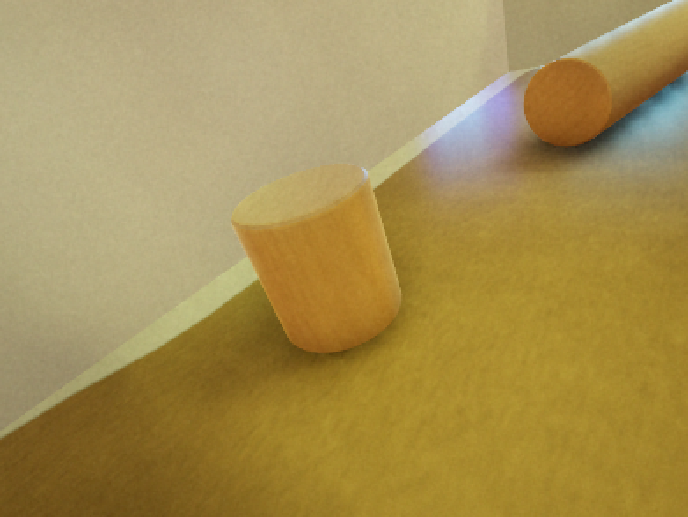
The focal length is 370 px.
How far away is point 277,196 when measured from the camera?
0.07 m

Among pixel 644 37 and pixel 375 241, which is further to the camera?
pixel 644 37

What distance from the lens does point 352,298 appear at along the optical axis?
0.229ft

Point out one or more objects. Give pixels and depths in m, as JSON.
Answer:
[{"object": "small wooden cylinder", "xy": [312, 268], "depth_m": 0.065}, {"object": "pale wooden cylinder", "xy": [586, 72], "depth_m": 0.108}]

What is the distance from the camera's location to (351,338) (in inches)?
2.90

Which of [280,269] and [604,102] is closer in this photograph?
[280,269]

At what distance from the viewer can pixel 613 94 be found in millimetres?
107

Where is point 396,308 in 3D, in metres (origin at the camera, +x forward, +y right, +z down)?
(0.079, 0.011, 0.011)

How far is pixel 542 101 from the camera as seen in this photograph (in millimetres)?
123

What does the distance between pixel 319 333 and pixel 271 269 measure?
16mm

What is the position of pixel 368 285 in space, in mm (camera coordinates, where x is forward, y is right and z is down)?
(71, 5, 5)

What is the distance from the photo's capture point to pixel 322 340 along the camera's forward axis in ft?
0.24

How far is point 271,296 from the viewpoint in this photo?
7.3 centimetres

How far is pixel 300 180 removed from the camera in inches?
3.06
